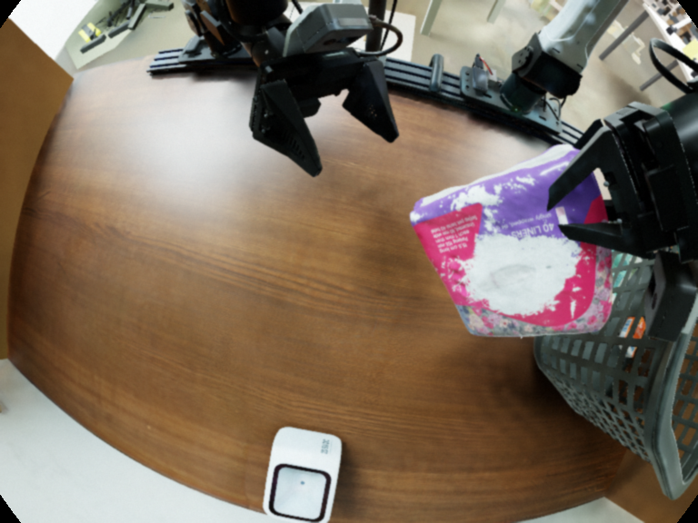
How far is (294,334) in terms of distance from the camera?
37.4cm

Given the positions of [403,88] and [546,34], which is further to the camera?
[403,88]

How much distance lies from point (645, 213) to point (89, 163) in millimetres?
754

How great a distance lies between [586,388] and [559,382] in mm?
85

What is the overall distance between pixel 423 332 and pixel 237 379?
268mm

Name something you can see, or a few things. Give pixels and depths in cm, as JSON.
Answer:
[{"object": "white barcode scanner", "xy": [313, 491], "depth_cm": 30.3}]

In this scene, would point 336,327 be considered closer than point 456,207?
No

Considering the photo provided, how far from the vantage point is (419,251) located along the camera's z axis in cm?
38.8

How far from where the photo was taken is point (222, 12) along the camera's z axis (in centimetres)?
15.5

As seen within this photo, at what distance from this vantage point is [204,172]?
394 millimetres

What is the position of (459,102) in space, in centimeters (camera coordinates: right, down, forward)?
(17.9, -25.9, 39.7)

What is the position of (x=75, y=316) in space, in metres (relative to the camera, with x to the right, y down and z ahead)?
(-0.514, 0.104, 0.365)

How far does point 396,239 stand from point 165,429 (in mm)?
479

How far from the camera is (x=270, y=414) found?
0.36m

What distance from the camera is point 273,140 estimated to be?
22.7cm

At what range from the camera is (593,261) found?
0.13 m

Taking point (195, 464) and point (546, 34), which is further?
point (195, 464)

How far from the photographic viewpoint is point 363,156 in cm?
40.0
